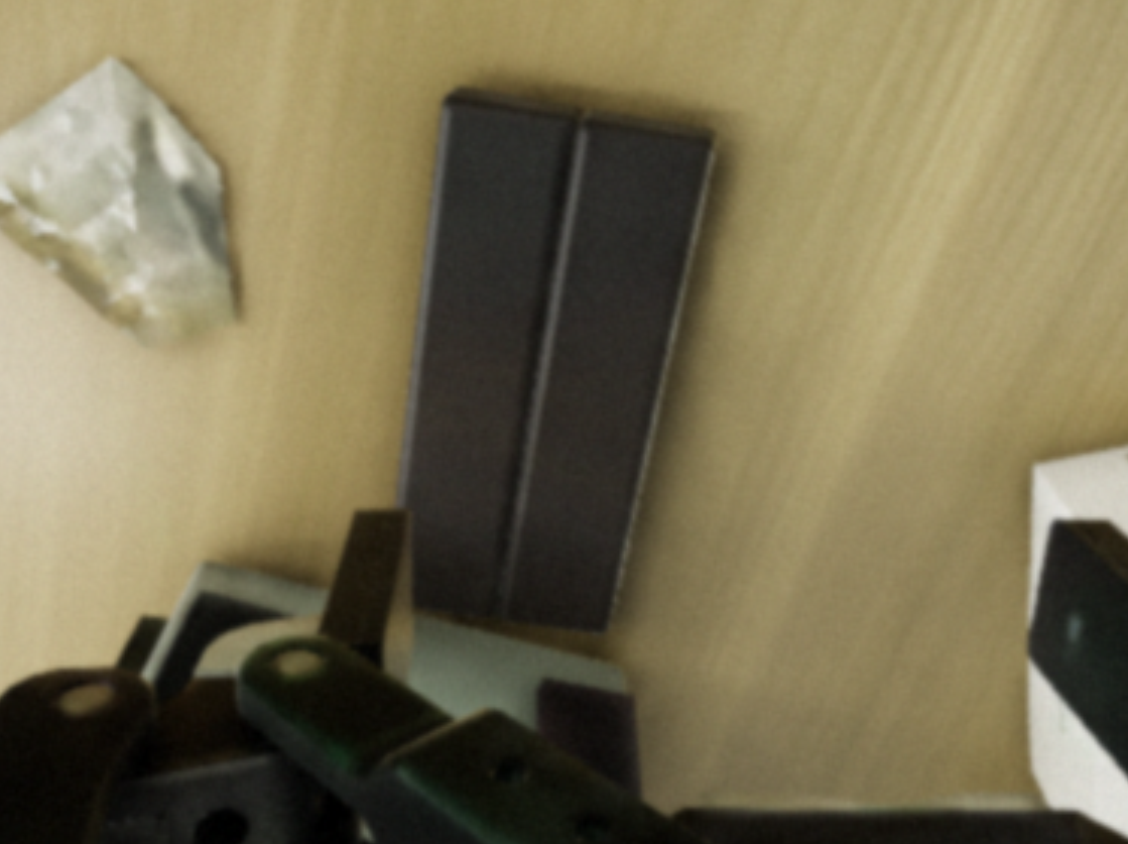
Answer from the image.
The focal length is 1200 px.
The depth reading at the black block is 32.2 centimeters.
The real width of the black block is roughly 6.6 centimeters.
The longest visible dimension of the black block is 14.4 centimeters.
